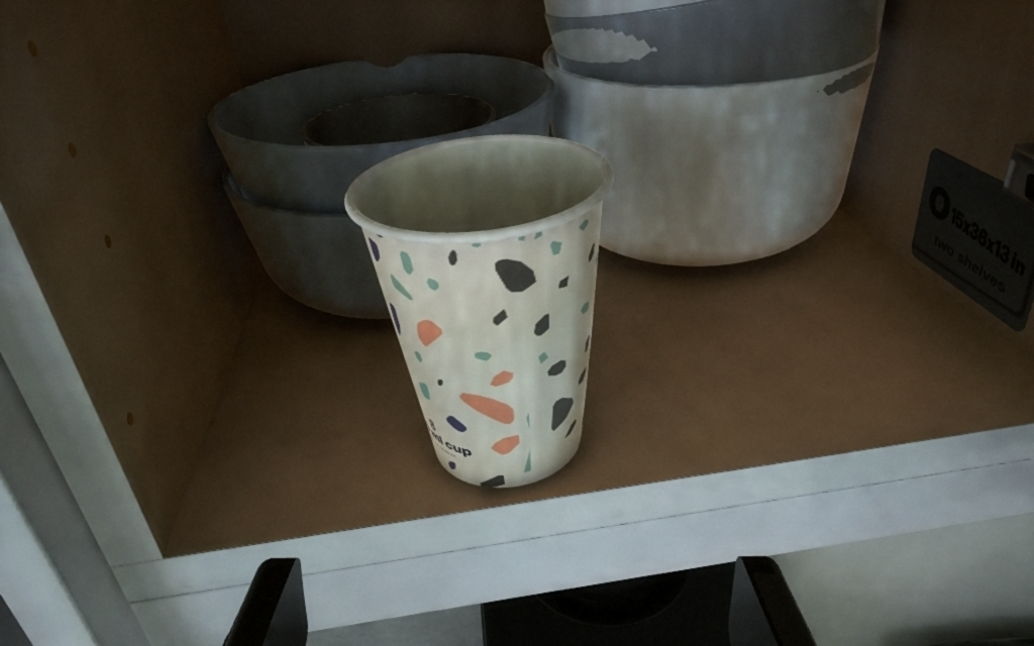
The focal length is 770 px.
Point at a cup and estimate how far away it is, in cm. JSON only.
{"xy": [505, 396], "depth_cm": 25.9}
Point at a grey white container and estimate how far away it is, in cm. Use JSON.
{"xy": [703, 185], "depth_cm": 37.7}
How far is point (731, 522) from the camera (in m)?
0.301
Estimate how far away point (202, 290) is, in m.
0.351
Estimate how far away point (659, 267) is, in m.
0.429
